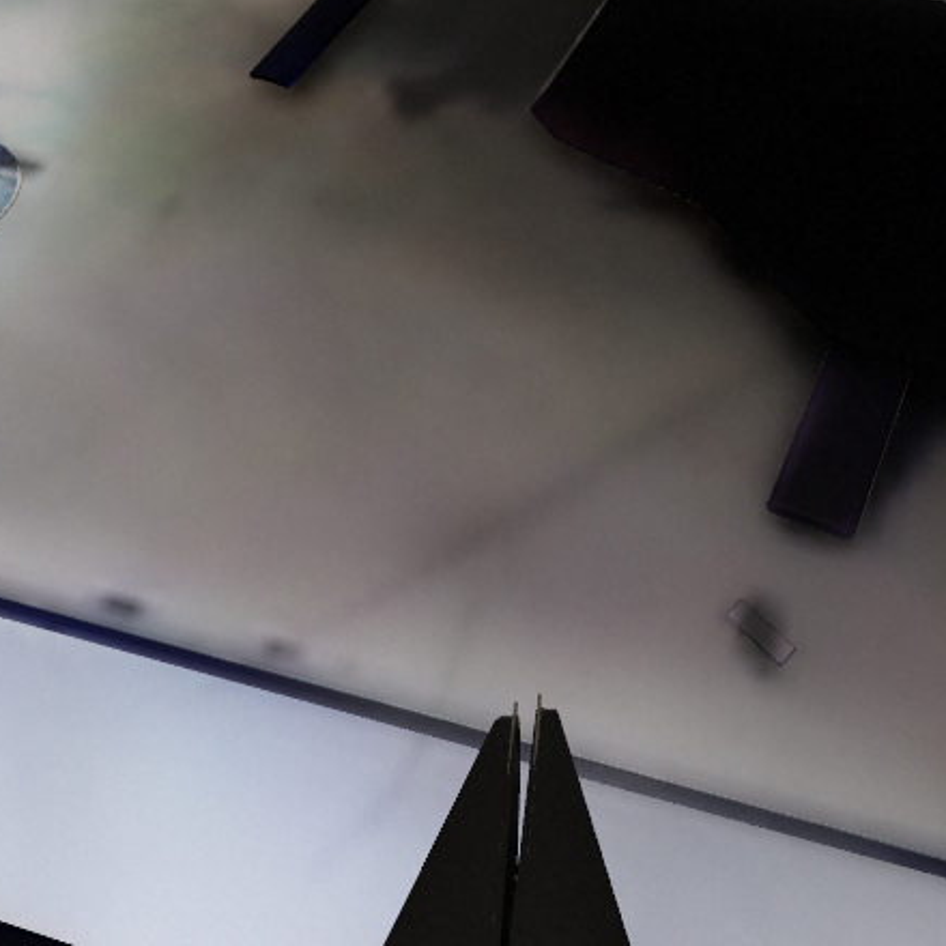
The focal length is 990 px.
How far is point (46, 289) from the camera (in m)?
0.179
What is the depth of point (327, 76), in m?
0.204
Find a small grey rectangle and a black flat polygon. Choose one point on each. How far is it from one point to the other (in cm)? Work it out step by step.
Small grey rectangle: pixel (766, 637), depth ≈ 14.7 cm
Black flat polygon: pixel (803, 147), depth ≈ 18.5 cm
Difference across the image ≈ 8.5 cm
Depth difference = 18.5 − 14.7 = 3.8 cm
Distance = √(difference across the image² + depth difference²) = √(8.5² + 3.8²) = 9.3 cm
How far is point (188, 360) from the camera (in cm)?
17.3
